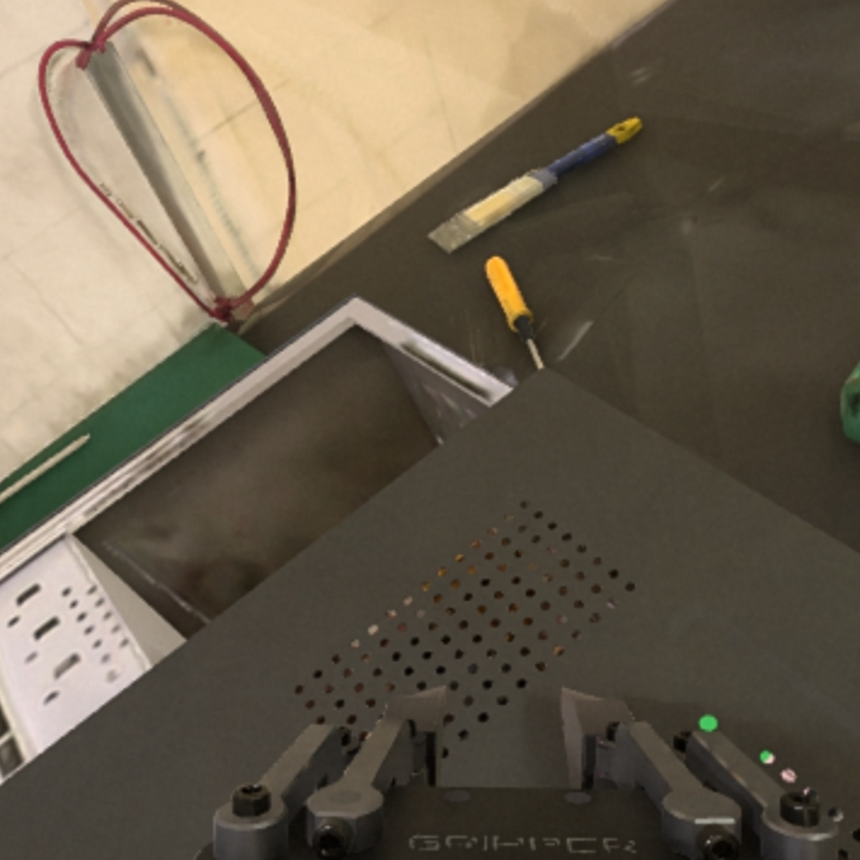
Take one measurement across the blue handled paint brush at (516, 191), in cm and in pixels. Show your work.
Physical size ≈ 24.2 cm
Edge pixels: (436, 244), (631, 118)
Size in pixels = √((631 − 436)² + (244 − 118)²) = 232 px
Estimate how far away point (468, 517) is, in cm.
34.0
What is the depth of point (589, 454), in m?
0.344
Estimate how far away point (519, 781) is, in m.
0.262
